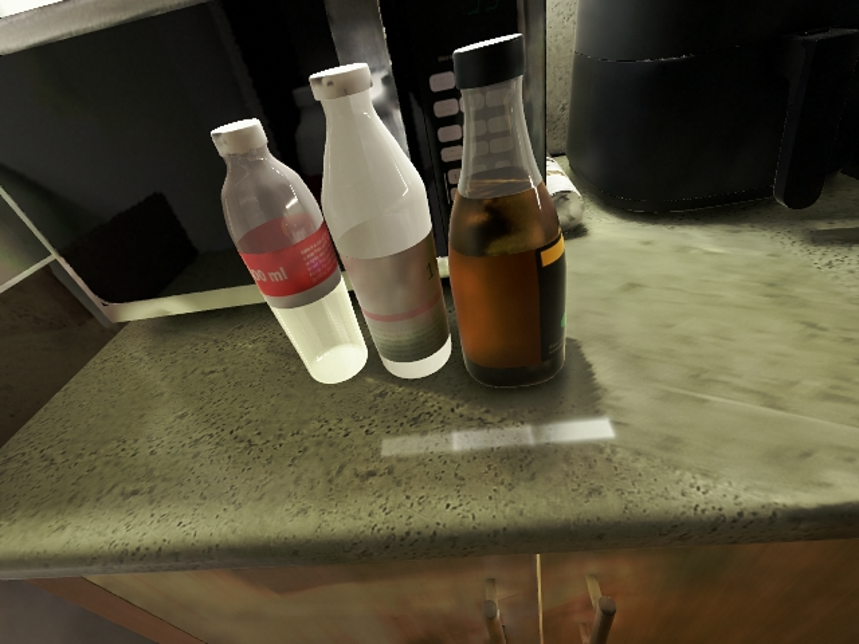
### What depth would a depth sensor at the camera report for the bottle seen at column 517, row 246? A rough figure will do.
22 cm.

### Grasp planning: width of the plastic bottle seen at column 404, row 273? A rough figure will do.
6 cm.

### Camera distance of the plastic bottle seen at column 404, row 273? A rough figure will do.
25 cm.

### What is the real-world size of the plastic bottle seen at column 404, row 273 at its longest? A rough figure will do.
19 cm.

